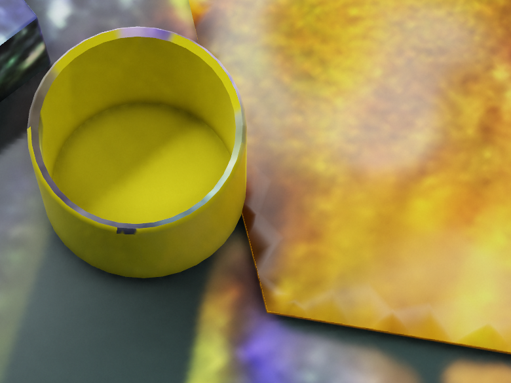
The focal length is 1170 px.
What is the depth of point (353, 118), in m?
0.472
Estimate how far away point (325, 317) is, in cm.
44.9
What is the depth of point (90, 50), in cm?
42.5
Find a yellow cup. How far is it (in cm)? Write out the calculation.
Pixel: (122, 178)
Edge pixels: (136, 27), (136, 277)
Apparent size = 277 − 27 = 250 px
Actual size ≈ 9.4 cm
Depth = focal length × actual size / apparent size = 1170 × 9.4 / 250 = 44.0 cm
